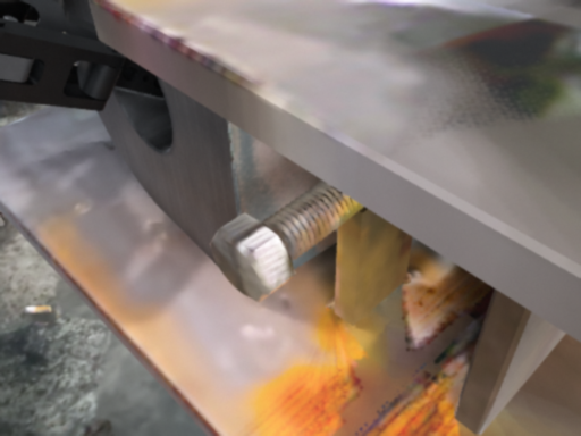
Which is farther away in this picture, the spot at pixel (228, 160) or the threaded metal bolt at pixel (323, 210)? the spot at pixel (228, 160)
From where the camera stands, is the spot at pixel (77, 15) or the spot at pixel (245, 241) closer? the spot at pixel (245, 241)
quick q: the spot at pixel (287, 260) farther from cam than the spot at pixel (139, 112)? nope
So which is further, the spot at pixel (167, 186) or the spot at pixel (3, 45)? the spot at pixel (167, 186)
